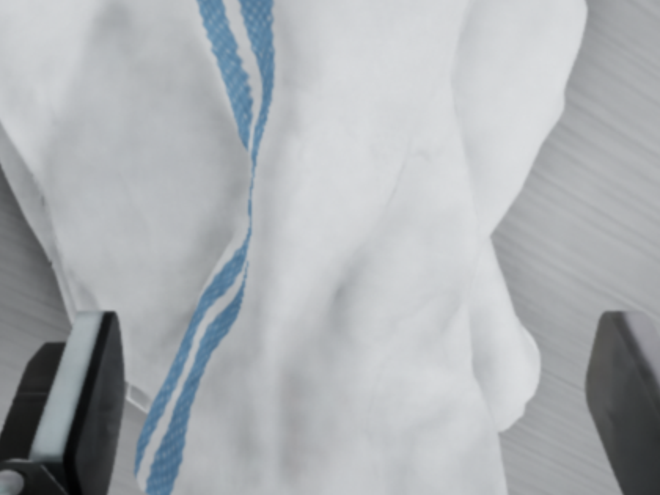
Checking: how far is the spot at 106,382 from the spot at 311,150? (in cm) No need to be exact. Spell it out. -> Five centimetres.
Checking: how far is the spot at 335,41 from the white blue striped towel located at 266,208? (in cm) No need to be exact. Spell it out. -> Three centimetres.
Checking: how far is the spot at 506,217 from the spot at 629,291? (in cm) No need to be exact. Spell it out. -> Five centimetres.
Checking: how far is the spot at 239,225 from the spot at 76,354? (in cm) No need to be exact. Spell it out. -> Seven centimetres.
